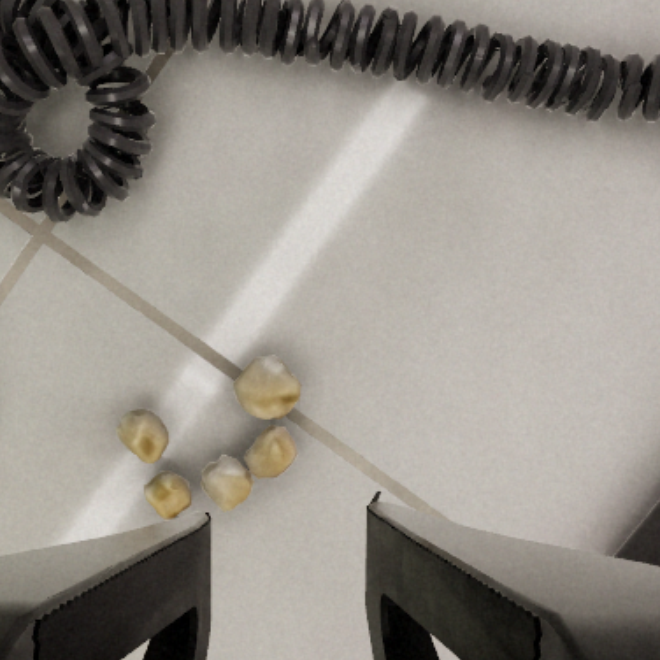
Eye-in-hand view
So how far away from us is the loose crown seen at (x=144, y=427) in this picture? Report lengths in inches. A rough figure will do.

6 inches from the camera.

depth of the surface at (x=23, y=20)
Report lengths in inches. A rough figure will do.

5 inches.

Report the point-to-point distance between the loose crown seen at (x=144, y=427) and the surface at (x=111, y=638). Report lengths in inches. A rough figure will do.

The distance is about 4 inches.

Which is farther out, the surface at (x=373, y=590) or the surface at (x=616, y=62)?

The surface at (x=616, y=62) is further.

